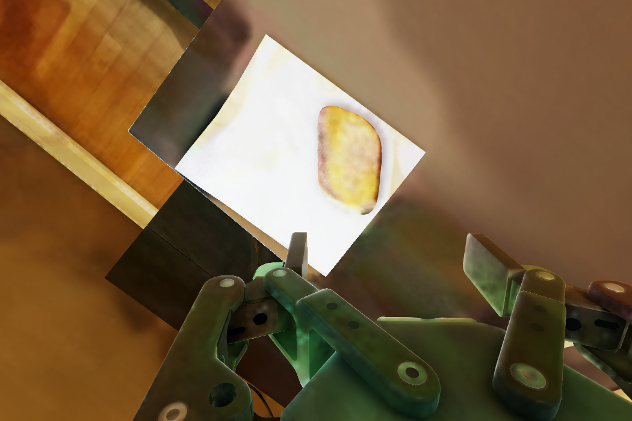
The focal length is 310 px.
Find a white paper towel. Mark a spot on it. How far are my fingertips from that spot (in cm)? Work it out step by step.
Where the fingertips would meet: at (381, 241), depth ≈ 16.8 cm
White paper towel: at (252, 151), depth ≈ 30.5 cm
Ahead = object depth - fingertip depth = 30.5 - 16.8 = 13.7 cm
Right of the fingertips ≈ -9.5 cm
Down from the fingertips ≈ -7.0 cm
Straight-line distance = √(ahead² + right² + down²) = √(13.7² + (-9.5)² + (-7.0)²) = 18.1 cm
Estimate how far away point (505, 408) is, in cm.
6.6
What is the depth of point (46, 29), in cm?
96.8
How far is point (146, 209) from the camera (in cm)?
111.4
